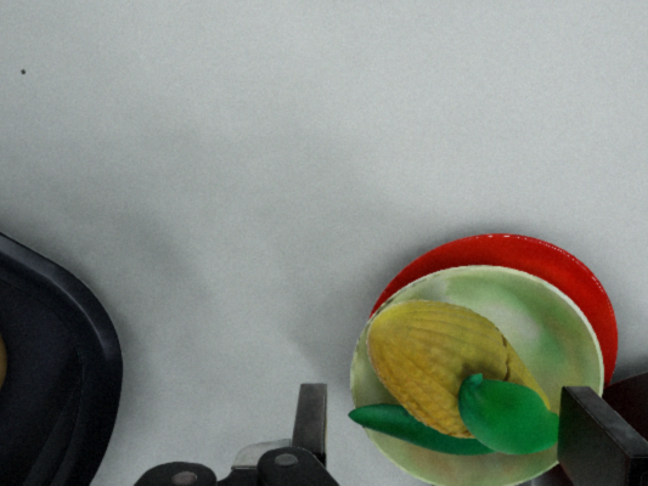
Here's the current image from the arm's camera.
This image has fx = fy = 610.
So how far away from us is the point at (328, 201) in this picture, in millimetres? around 232 millimetres
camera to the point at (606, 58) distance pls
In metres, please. around 0.213 metres
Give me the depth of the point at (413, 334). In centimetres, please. around 17.9 centimetres
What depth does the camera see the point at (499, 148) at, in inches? around 8.8 inches
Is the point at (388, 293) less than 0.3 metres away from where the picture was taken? yep
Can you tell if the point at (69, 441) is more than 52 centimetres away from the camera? nope
